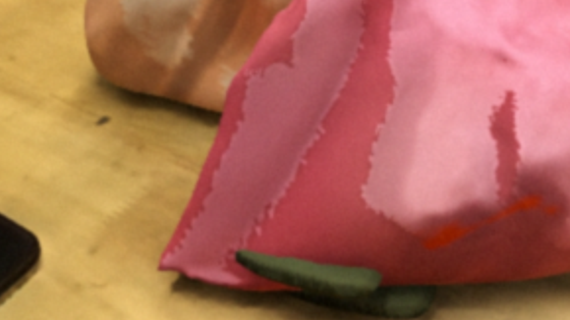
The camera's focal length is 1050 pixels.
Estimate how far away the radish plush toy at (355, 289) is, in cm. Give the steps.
Physical span: about 6.5 cm
Opposite edges: (245, 267), (430, 304)
Span in pixels = sqrt((430 - 245)^2 + (304 - 267)^2) = 189 px
Depth = focal length * physical span / span in pixels = 1050 * 6.5 / 189 = 36.1 cm
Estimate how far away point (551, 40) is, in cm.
34.9
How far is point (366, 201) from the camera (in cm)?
34.7
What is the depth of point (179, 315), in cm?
37.5
